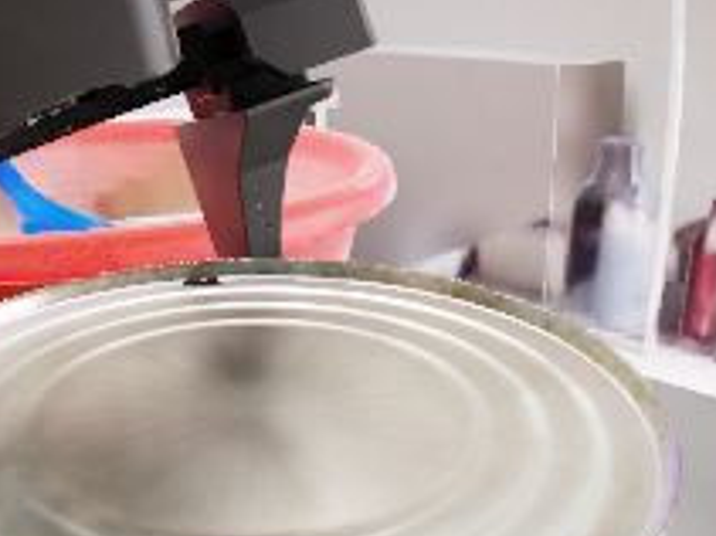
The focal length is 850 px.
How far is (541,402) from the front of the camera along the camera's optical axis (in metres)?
0.159

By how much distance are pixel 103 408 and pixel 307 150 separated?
15.29 inches

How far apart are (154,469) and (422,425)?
0.159 ft

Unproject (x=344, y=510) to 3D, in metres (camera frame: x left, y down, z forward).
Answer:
(0.002, 0.037, 0.124)

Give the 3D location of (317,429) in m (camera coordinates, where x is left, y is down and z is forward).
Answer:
(0.007, 0.028, 0.147)

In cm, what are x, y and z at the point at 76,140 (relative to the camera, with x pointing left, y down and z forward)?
(19.6, -9.1, 56.8)

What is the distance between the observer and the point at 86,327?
187 millimetres

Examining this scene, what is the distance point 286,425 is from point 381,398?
0.021m

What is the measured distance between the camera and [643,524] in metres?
0.122

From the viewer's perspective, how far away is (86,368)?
0.552 feet

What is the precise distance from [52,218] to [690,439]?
399mm

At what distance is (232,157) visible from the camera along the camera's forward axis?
0.218 meters

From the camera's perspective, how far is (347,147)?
1.595 feet

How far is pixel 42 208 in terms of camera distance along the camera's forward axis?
20.05 inches

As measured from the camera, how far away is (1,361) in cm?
16.9

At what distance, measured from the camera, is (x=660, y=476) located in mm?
135
